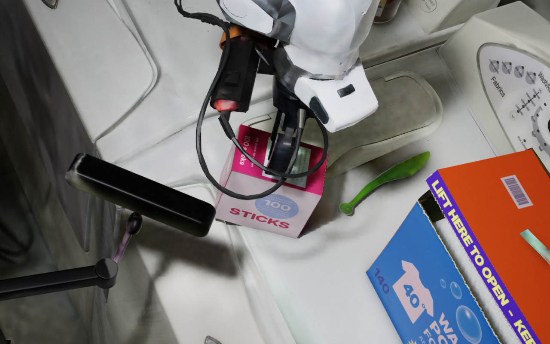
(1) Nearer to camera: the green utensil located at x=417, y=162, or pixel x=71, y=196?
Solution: The green utensil located at x=417, y=162.
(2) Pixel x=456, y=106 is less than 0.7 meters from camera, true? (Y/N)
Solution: N.
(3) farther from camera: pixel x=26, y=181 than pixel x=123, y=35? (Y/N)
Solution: Y.
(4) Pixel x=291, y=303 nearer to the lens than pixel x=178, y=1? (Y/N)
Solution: Y.
